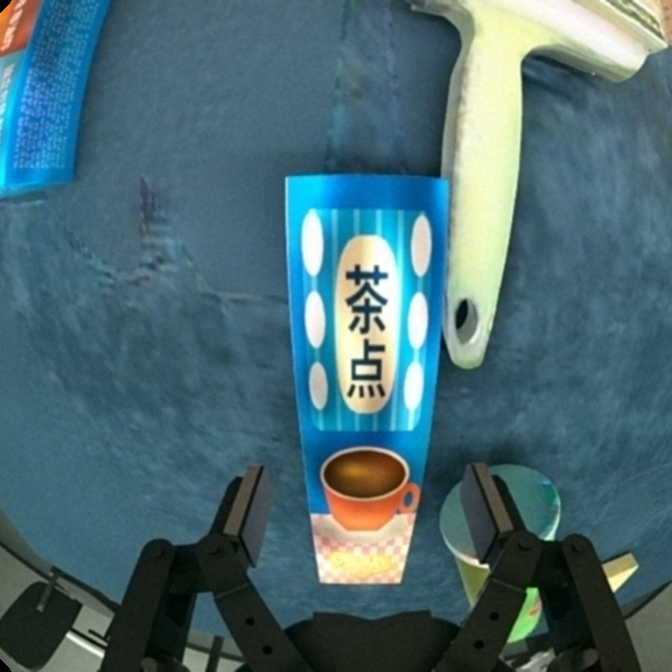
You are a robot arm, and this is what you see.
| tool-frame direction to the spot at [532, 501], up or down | Down. |
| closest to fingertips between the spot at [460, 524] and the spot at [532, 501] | The spot at [460, 524]. |
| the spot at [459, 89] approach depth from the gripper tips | 1.0 inches. |
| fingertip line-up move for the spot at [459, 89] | Right: 1.4 inches; up: 6.0 inches. |
